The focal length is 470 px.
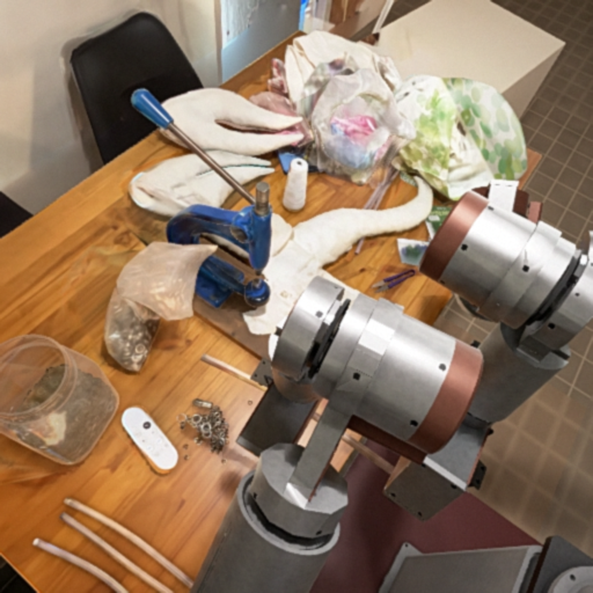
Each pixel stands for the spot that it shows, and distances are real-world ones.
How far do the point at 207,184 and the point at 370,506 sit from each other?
2.847 ft

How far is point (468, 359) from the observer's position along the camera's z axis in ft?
0.804

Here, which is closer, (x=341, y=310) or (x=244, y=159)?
(x=341, y=310)

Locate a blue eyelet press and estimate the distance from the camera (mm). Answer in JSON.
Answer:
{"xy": [240, 288], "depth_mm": 829}

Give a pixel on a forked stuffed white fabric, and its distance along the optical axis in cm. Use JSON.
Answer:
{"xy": [199, 122], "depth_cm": 103.5}

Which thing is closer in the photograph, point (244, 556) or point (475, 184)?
point (244, 556)

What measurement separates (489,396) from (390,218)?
692 millimetres

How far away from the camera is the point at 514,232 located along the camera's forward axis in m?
0.291

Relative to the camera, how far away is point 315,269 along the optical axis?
0.908 meters

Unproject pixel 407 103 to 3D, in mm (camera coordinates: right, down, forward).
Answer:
(242, -422, 1018)

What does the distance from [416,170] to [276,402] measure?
0.819 metres

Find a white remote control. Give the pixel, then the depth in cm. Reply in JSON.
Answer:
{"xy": [134, 421], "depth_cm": 74.2}

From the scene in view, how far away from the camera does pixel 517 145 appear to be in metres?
1.134

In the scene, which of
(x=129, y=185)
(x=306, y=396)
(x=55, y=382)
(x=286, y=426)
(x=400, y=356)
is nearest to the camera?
(x=400, y=356)

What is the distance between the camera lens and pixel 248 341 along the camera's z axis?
0.828m

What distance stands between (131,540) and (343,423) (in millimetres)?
561

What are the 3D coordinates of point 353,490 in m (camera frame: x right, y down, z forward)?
(0.146, 0.493, 1.183)

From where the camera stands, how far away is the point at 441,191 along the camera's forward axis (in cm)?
104.2

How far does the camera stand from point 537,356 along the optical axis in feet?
1.049

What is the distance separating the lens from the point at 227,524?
29.6 centimetres
